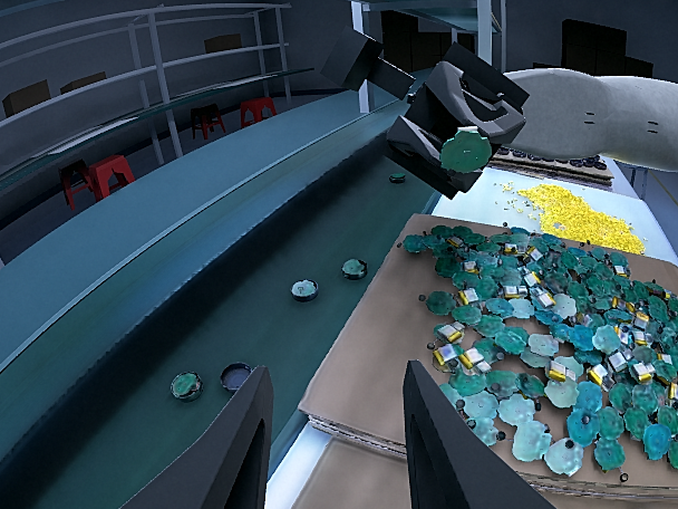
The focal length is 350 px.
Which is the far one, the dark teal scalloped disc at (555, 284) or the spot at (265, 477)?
the dark teal scalloped disc at (555, 284)
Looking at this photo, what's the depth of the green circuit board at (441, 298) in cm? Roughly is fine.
29 cm
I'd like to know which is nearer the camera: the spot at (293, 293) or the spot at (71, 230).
the spot at (293, 293)
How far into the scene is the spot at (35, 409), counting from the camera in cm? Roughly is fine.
25 cm
